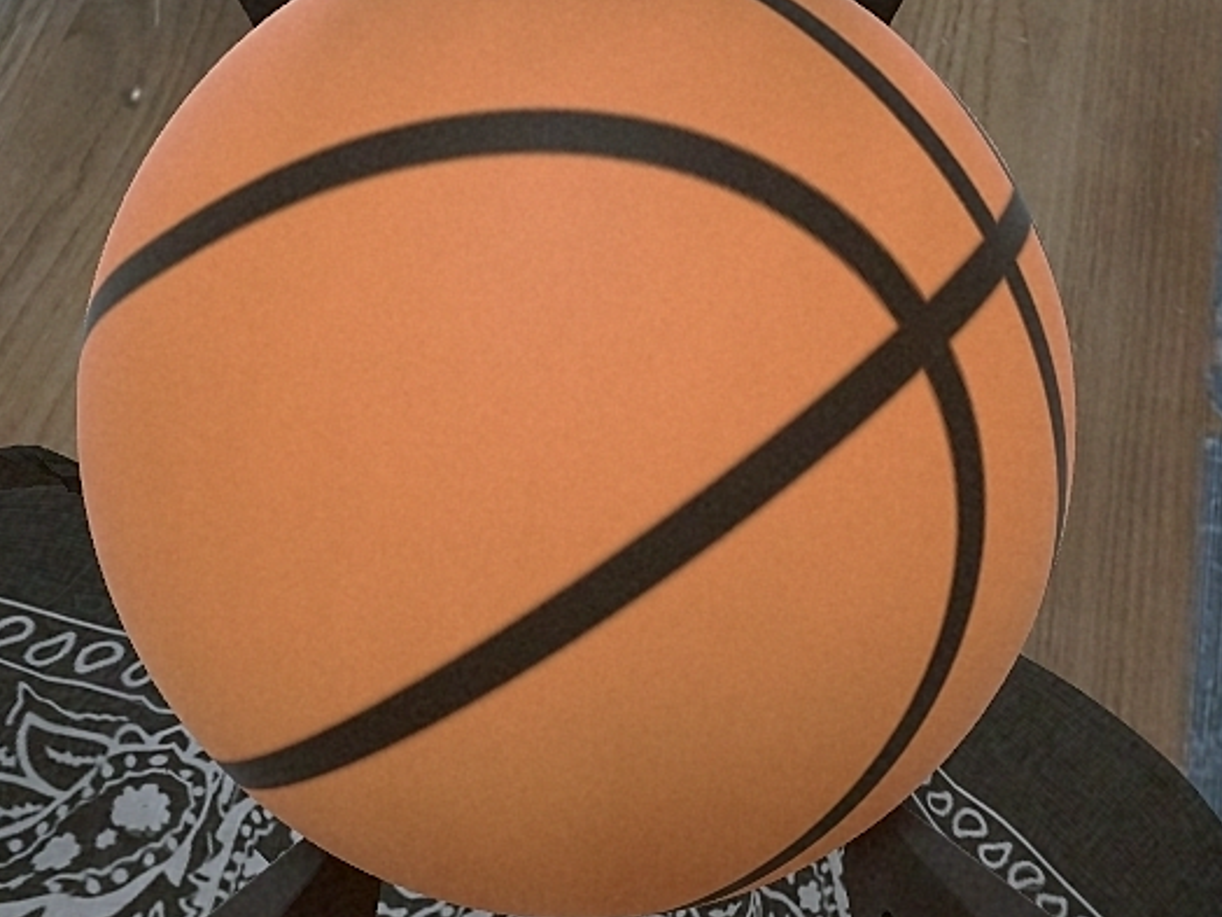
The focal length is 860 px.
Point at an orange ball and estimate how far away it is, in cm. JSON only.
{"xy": [609, 330], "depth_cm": 5.8}
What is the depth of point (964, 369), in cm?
6.7
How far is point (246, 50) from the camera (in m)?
0.074
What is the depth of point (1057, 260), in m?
0.305
